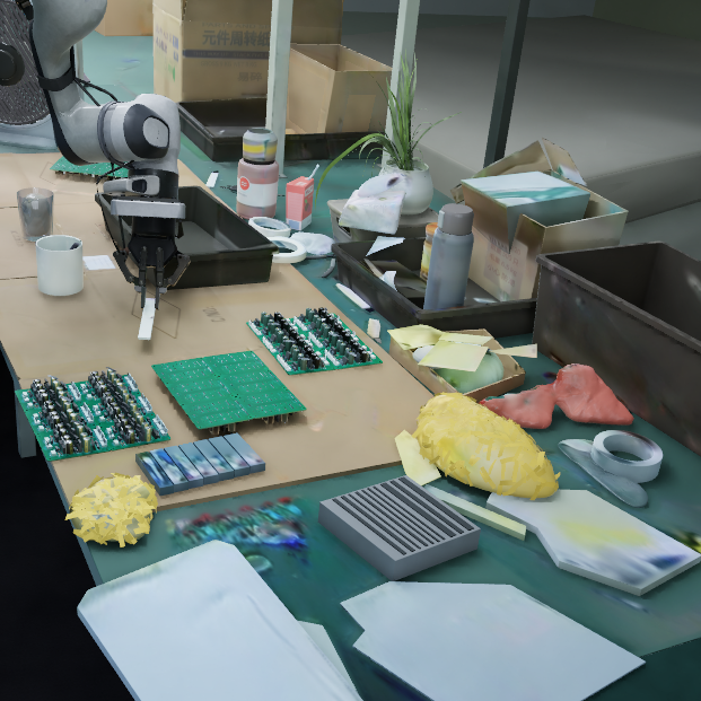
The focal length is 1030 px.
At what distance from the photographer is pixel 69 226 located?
7.296 ft

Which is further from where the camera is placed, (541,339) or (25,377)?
(541,339)

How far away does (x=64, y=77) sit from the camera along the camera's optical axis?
170.1 centimetres

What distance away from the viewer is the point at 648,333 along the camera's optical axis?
1.653 meters

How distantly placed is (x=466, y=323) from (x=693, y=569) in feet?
2.236

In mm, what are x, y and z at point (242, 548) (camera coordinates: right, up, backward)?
(-137, -249, -1297)

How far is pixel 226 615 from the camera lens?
1160 millimetres

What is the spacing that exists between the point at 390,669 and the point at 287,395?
0.574m

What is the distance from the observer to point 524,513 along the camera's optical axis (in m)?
1.402

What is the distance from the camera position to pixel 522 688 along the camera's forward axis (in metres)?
1.114

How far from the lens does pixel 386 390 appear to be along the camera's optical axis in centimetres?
169.4

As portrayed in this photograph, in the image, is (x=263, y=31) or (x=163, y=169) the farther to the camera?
(x=263, y=31)

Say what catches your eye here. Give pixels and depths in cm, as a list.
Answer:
- white papers (534, 649): 117.1 cm
- white flat slab (604, 529): 138.3 cm
- cardboard tray (438, 356): 171.5 cm

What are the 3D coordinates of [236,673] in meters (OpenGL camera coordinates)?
(-0.120, -0.341, -1.082)

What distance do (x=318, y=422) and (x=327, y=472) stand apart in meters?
0.138

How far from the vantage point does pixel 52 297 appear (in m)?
1.894

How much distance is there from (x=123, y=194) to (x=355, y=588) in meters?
0.835

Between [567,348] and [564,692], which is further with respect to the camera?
[567,348]
